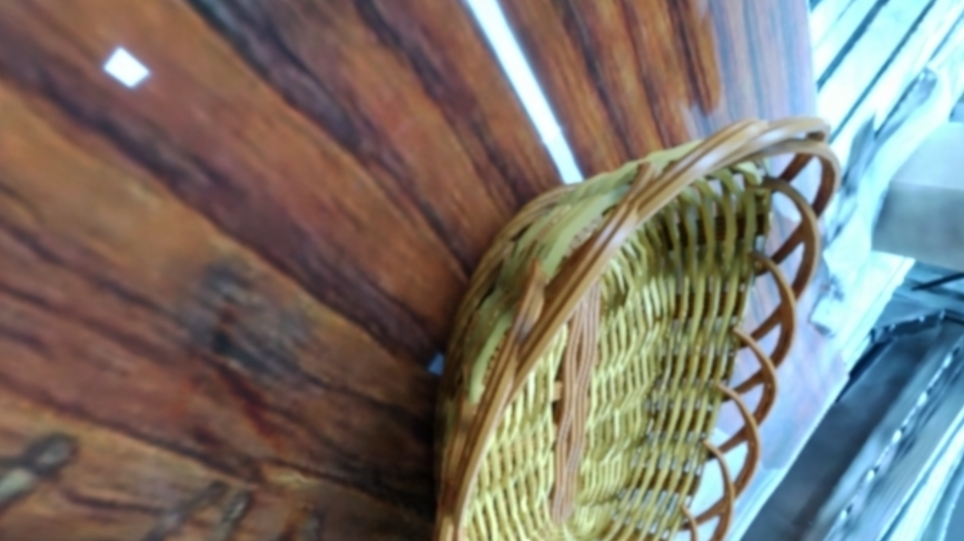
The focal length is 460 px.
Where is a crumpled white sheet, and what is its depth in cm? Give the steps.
Location: (850, 260)
Opposite edges: (831, 338), (915, 88)
Span in the image = √((915 - 831)² + (338 - 88)²) = 264 px
Actual span ≈ 16.5 cm
Depth = focal length × actual span / span in the image = 460 × 16.5 / 264 = 28.8 cm
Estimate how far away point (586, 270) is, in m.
0.07
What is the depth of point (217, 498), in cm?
10.9
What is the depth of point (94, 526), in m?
0.10
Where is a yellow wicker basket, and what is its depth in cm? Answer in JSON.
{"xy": [534, 304], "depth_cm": 8.5}
